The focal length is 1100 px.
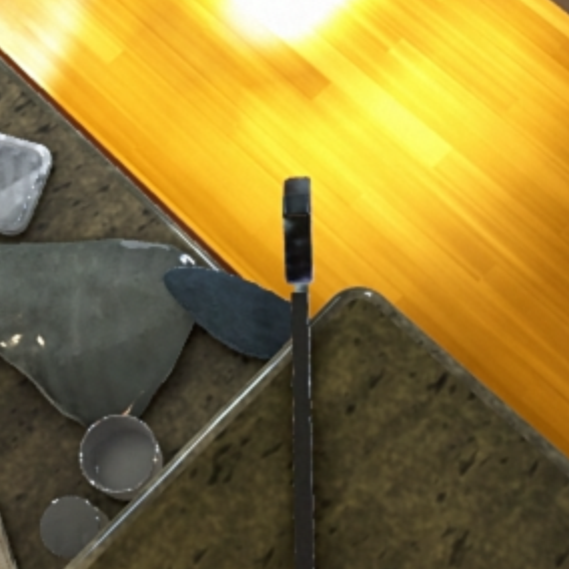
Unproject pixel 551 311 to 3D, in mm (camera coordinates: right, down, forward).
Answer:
(488, 49, 2038)

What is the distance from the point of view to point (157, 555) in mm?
840

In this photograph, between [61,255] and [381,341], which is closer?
[381,341]

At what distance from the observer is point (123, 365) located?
3.422ft

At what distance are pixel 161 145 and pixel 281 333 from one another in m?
1.167

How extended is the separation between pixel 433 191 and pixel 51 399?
1224mm

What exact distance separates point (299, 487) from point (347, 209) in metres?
1.303

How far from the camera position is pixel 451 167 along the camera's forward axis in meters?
2.130

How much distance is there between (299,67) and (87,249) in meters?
1.206

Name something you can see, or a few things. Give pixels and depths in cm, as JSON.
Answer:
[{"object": "grey cloth", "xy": [49, 303], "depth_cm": 105.7}, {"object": "gray cup", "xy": [117, 461], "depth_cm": 103.2}]

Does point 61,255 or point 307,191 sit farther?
point 61,255

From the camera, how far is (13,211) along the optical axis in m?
1.113

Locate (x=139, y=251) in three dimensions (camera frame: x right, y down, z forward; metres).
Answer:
(-0.144, -0.033, 1.087)

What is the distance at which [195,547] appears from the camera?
842 millimetres

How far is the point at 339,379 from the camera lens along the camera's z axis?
34.79 inches

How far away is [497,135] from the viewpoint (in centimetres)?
215.1

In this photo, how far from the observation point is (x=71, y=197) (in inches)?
44.16
